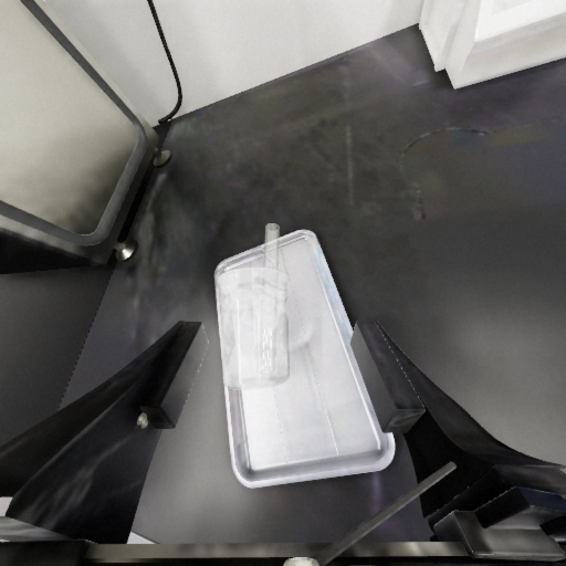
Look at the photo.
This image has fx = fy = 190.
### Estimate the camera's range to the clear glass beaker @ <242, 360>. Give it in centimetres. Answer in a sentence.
In this image, the depth of the clear glass beaker @ <242, 360> is roughly 15.6 centimetres.

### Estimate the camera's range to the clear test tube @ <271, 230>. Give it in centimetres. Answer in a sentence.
In this image, the depth of the clear test tube @ <271, 230> is roughly 23.8 centimetres.

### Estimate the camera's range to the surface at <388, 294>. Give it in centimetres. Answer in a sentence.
In this image, the depth of the surface at <388, 294> is roughly 20.2 centimetres.

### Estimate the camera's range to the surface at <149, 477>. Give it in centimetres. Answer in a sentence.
In this image, the depth of the surface at <149, 477> is roughly 21.1 centimetres.

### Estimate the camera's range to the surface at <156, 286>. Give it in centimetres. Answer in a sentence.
In this image, the depth of the surface at <156, 286> is roughly 31.0 centimetres.

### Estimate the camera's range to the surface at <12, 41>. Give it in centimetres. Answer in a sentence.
In this image, the depth of the surface at <12, 41> is roughly 22.6 centimetres.

